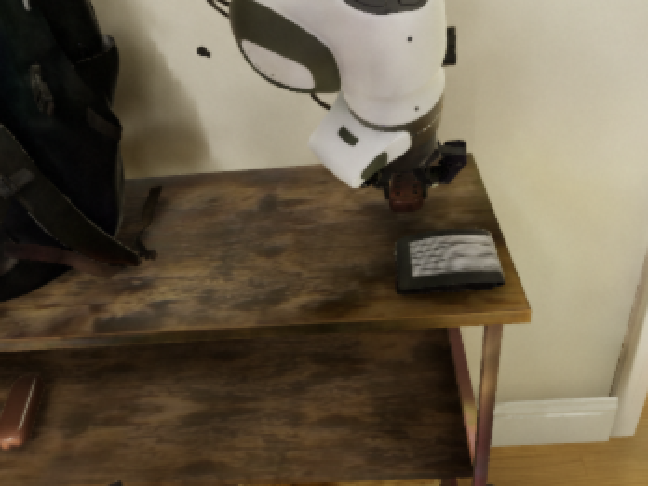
depth check: the surface at (596, 274) vs the surface at (94, 343), which is farther

surface at (596, 274)

Camera-to-glasses case at pixel (23, 419) range, in cm?

89.9

More than 200cm between the camera and the surface at (581, 343)? Return a boolean.

False

camera-to-surface at (522, 453) minus camera-to-surface at (542, 269), in cm?

26.6

For this image, determine the depth of the surface at (27, 285). Answer in cm.

68.0

Straight-line distance, the glasses case at pixel (23, 419) to the surface at (542, 269), in cm?

89.6

